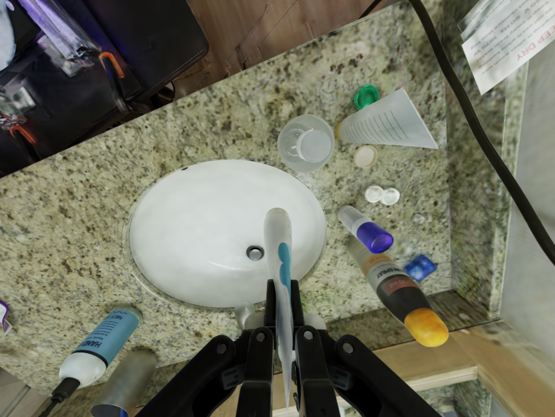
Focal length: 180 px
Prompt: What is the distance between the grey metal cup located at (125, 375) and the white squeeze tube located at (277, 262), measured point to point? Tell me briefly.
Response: The distance is about 22.0 in.

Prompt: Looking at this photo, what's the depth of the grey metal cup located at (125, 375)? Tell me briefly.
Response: I'd estimate 16.2 in.

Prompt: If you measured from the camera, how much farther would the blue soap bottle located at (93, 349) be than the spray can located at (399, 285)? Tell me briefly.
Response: Around 3.8 in deeper.

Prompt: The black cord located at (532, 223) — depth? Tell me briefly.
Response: Roughly 6.5 in.

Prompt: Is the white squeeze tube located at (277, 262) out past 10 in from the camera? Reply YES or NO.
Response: NO

